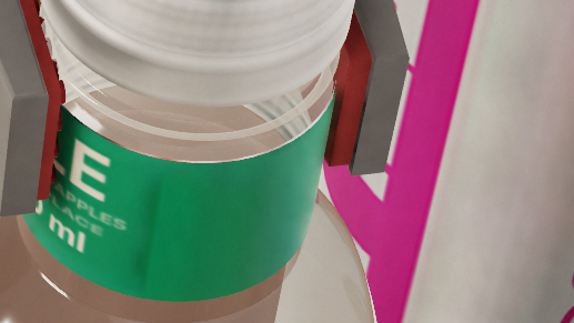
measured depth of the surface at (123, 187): 0.473 m
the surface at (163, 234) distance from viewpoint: 0.478 m
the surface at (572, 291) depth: 0.725 m
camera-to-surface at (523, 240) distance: 0.708 m
